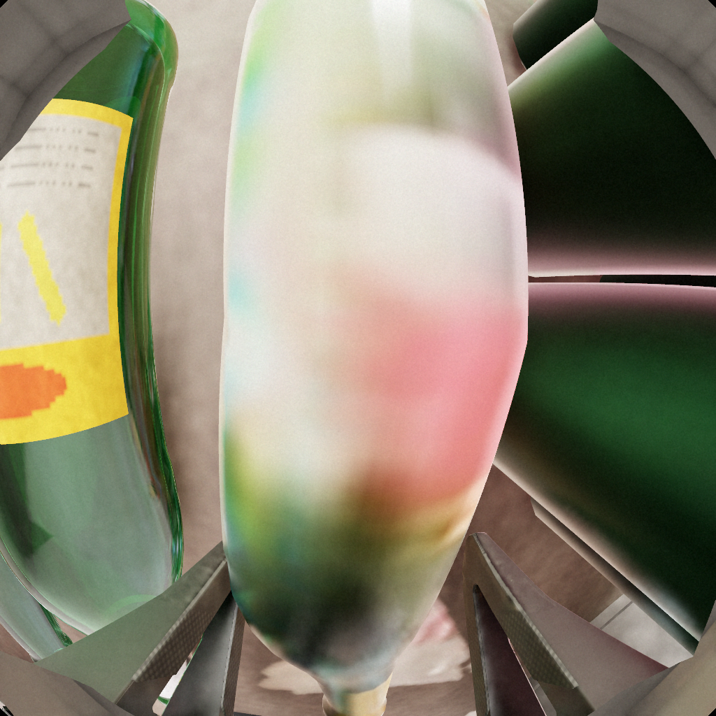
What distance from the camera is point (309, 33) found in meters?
0.038

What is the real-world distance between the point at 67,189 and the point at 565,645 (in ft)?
0.411

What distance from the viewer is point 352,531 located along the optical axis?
49mm

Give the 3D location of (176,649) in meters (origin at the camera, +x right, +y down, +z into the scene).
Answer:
(-0.034, 0.055, 0.042)

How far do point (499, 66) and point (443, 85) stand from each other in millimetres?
23

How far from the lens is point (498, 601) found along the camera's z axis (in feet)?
0.198

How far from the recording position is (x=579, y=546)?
0.099m

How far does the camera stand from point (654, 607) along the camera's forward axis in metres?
0.057

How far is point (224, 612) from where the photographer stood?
72 millimetres

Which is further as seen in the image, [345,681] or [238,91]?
[345,681]

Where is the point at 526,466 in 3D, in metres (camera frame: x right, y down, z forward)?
(0.039, 0.025, 0.071)

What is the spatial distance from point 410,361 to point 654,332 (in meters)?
0.044

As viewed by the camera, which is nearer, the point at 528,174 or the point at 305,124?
the point at 305,124

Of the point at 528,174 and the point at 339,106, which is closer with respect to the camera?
the point at 339,106

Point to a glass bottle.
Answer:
(370, 536)

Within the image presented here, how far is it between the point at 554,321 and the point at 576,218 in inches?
0.96

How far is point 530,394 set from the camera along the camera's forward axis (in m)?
0.068

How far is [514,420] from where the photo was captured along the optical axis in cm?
7.3
